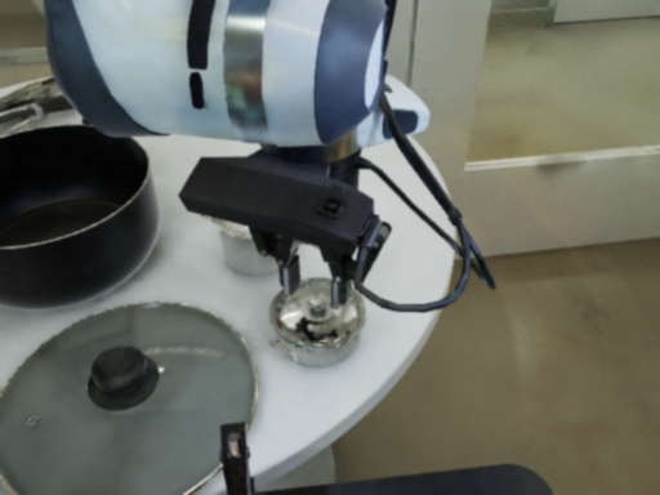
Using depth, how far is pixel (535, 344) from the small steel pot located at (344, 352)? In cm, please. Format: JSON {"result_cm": 110.1}
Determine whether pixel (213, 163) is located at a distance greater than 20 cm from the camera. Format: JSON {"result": true}
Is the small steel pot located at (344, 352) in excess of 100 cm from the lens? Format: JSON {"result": false}
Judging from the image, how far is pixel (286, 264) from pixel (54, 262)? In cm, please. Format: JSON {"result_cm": 24.1}
